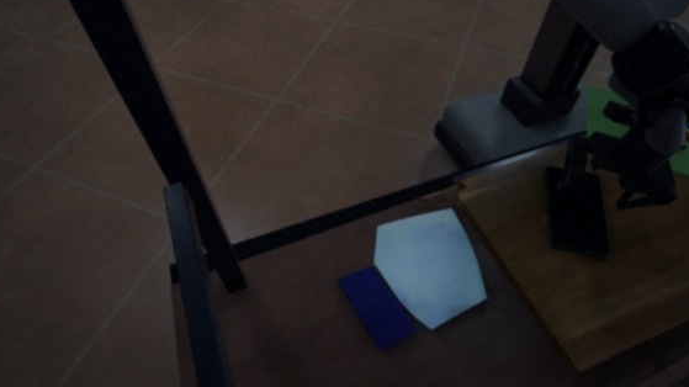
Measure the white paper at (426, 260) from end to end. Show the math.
Physical size: about 16.6 cm
Edges: (404, 219), (457, 315)
Apparent size = sqrt((457 - 404)^2 + (315 - 219)^2) = 110 px
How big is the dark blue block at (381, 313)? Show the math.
Physical size: about 11.2 cm
Edges: (357, 272), (398, 341)
Apparent size = sqrt((398 - 357)^2 + (341 - 272)^2) = 80 px
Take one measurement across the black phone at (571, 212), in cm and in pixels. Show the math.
Physical size: about 9.3 cm
Edges: (547, 214), (604, 210)
Apparent size = sqrt((604 - 547)^2 + (214 - 210)^2) = 57 px
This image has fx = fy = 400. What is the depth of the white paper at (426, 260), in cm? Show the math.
Depth = focal length * physical size / apparent size = 400 * 16.6 / 110 = 60.4 cm
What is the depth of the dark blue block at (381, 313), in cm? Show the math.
Depth = focal length * physical size / apparent size = 400 * 11.2 / 80 = 56.0 cm
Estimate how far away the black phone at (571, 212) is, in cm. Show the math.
Depth = focal length * physical size / apparent size = 400 * 9.3 / 57 = 65.3 cm
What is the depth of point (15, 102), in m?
1.564
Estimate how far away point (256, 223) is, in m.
1.188
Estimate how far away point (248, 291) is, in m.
0.598
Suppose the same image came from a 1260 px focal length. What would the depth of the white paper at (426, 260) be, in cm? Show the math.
Depth = focal length * physical size / apparent size = 1260 * 16.6 / 110 = 190.1 cm
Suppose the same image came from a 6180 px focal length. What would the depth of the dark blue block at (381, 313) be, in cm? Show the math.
Depth = focal length * physical size / apparent size = 6180 * 11.2 / 80 = 865.2 cm
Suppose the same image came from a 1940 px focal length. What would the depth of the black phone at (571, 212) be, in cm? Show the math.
Depth = focal length * physical size / apparent size = 1940 * 9.3 / 57 = 316.5 cm
